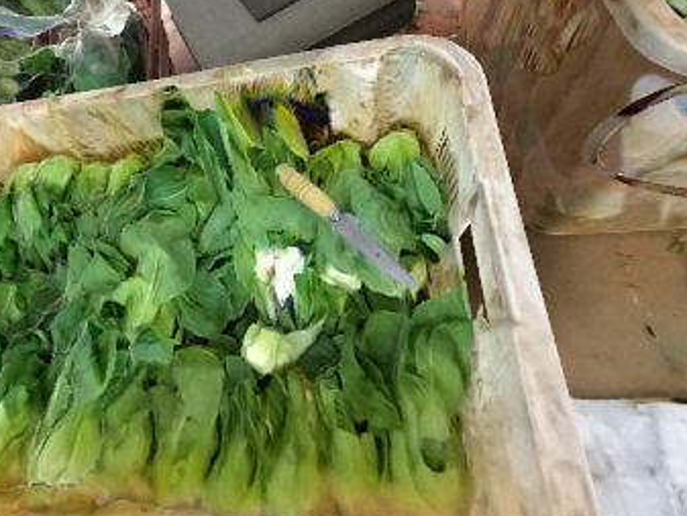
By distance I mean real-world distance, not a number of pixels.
Q1. What is the direct line distance between the point at (x=594, y=453) and the point at (x=533, y=480)?
A1. My estimate is 35.4 centimetres.

Q2. Is it the point at (x=290, y=457) or the point at (x=594, y=453) that's closer to the camera?
A2. The point at (x=290, y=457) is closest.

Q3. From where the camera is, is the point at (x=545, y=229) the more distant one compared to the point at (x=284, y=282)? Write 1 for yes and 0 for no.
A3. 1

Q4. From where this photo was taken, how far away is the point at (x=54, y=370)?
A4. Close to 29.4 centimetres.

Q5. is the camera less than 8.8 centimetres away from the point at (x=533, y=480)
Write 1 for yes and 0 for no.
A5. 0

